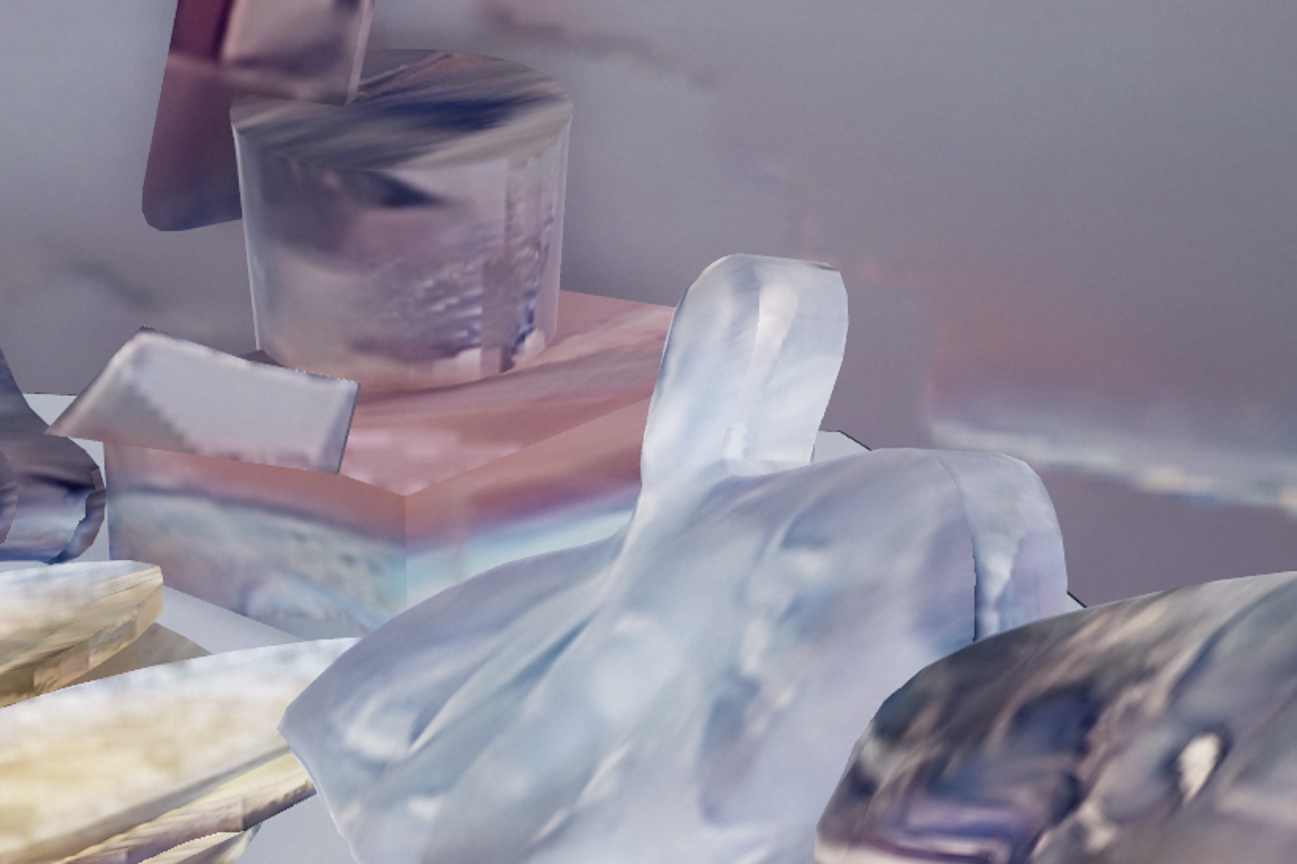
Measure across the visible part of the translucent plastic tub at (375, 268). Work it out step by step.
Physical span ≈ 11.7 cm
Edges: (162, 77), (572, 107)
Span in the image = √((572 − 162)² + (107 − 77)²) = 411 px
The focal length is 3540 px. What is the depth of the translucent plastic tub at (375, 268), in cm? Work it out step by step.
Depth = focal length × physical span ÷ span in the image = 3540 × 11.7 ÷ 411 = 100.8 cm
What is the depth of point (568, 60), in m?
1.034
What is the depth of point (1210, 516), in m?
1.066
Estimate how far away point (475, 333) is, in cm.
96.7
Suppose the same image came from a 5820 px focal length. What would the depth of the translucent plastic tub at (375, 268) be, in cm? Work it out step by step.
Depth = focal length × physical span ÷ span in the image = 5820 × 11.7 ÷ 411 = 165.7 cm
